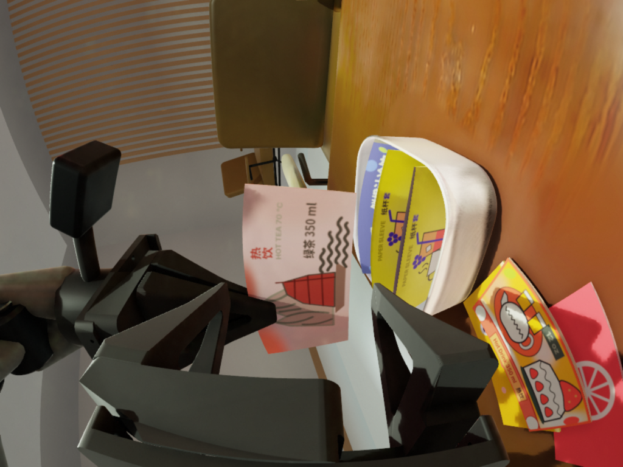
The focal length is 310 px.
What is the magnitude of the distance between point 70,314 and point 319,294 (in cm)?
15.8

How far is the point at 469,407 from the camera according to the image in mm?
79

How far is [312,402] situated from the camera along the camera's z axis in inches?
2.50

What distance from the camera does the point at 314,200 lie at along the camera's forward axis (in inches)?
6.11

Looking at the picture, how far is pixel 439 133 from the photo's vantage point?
0.739 feet

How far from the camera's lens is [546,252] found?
147mm

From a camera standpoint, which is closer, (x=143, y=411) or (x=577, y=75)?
(x=143, y=411)

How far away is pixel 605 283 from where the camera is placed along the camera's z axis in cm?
10.9

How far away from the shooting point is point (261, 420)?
6.0 cm

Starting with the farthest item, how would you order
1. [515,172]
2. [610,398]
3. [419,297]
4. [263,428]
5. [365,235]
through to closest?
[365,235]
[419,297]
[515,172]
[610,398]
[263,428]

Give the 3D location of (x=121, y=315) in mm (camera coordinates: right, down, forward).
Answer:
(-94, 41, 133)

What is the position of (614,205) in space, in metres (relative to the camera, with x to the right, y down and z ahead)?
(0.145, -0.014, 0.100)

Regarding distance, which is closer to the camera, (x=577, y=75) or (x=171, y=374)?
(x=171, y=374)

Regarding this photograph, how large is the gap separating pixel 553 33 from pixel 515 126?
0.206 feet

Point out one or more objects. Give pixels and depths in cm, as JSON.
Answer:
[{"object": "orange printed paper", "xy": [555, 369], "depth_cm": 13.3}, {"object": "pale pink illustrated card", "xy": [294, 253], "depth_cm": 16.7}]

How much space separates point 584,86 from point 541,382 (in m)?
0.170

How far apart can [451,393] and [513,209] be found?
0.139m

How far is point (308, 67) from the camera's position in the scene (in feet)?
3.102
